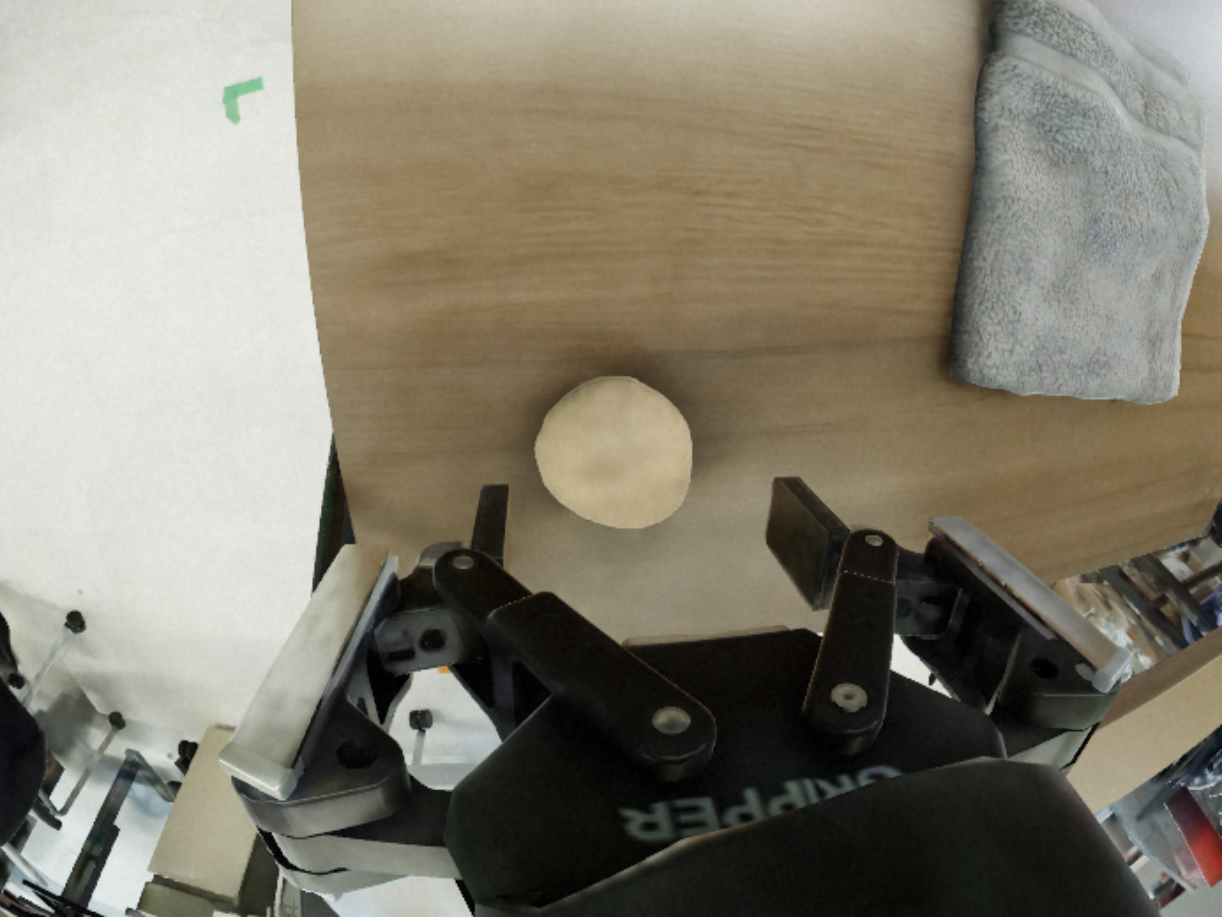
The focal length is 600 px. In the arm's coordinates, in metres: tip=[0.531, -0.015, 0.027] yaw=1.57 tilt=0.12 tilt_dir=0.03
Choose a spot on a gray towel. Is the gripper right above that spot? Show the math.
Gray towel: pixel (1079, 89)
Spot straight below the gripper: (632, 472)
Gap right in the image ≈ 0.173 m
Gap up in the image ≈ 0.143 m
Image right, in the arm's axes = (cos(yaw), sin(yaw)) = (cos(1.57), sin(1.57)) = (0.001, 1.000)
Image up, in the arm's axes = (-sin(yaw), cos(yaw)) = (-1.000, 0.001)
Move = gap right × image right + gap up × image up = 0.173 × (0.001, 1.000) + 0.143 × (-1.000, 0.001) = (-0.143, 0.173) m
Target = tip + move = (0.531, -0.015) + (-0.143, 0.173) = (0.388, 0.158) m
Length of the move = √((-0.143)² + 0.173²) = 0.224 m
Lined up (within 0.02 m)? 0.224 ≥ 0.02, so no
